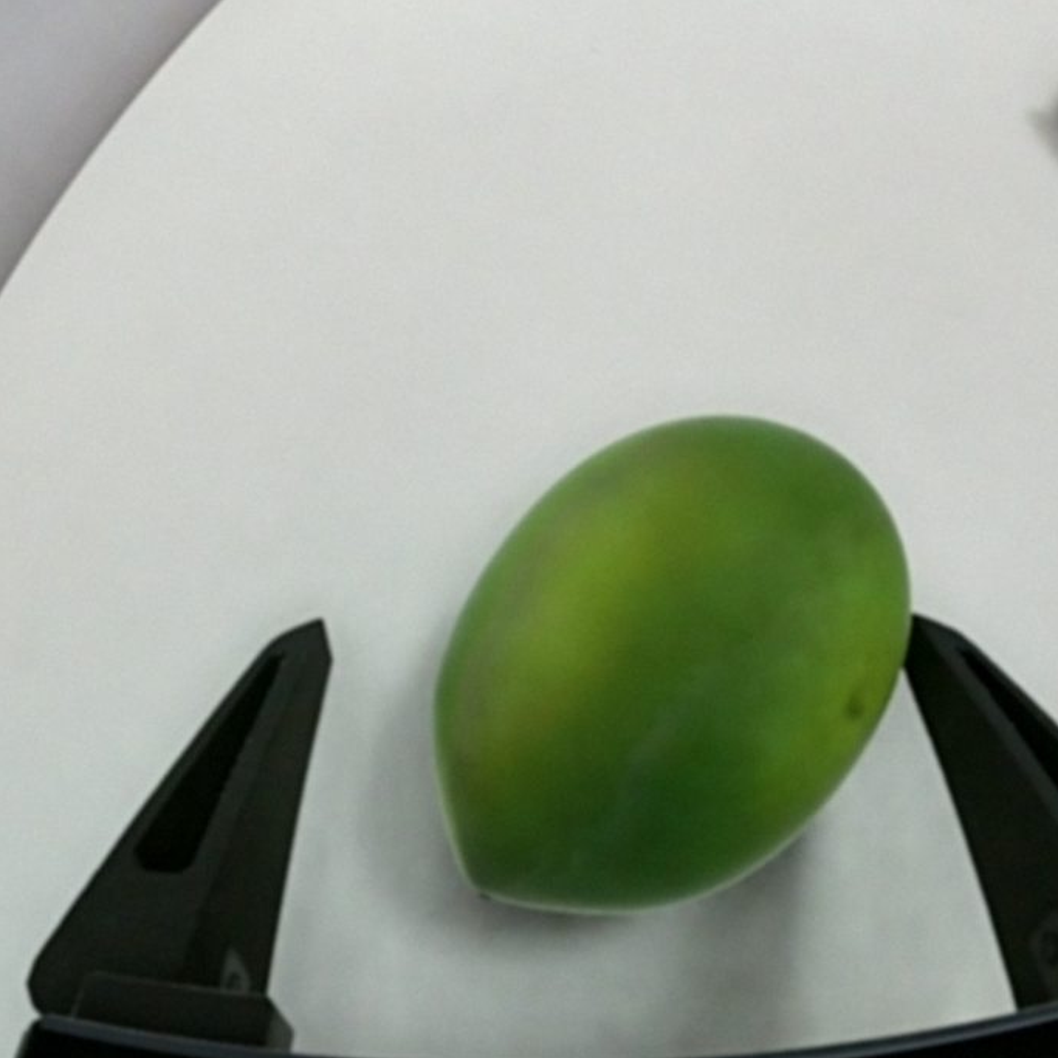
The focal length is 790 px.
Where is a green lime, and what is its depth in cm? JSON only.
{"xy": [651, 758], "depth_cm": 9.0}
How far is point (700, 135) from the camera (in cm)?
19.2
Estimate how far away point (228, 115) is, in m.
0.195
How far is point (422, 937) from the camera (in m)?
0.141
